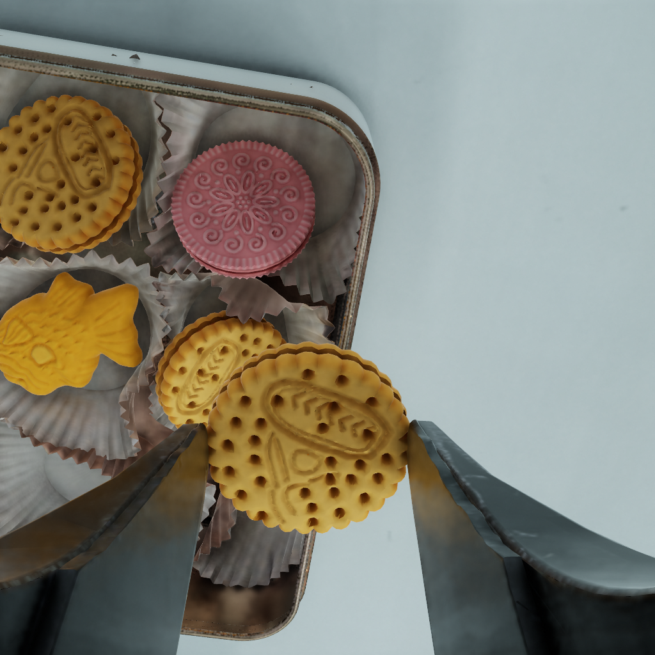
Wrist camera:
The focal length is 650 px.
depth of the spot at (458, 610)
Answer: It's about 100 mm away.
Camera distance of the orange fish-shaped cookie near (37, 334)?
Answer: Depth: 220 mm.
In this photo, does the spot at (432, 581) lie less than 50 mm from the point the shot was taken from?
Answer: No.
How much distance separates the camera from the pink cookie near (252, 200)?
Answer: Roughly 199 mm from the viewpoint.
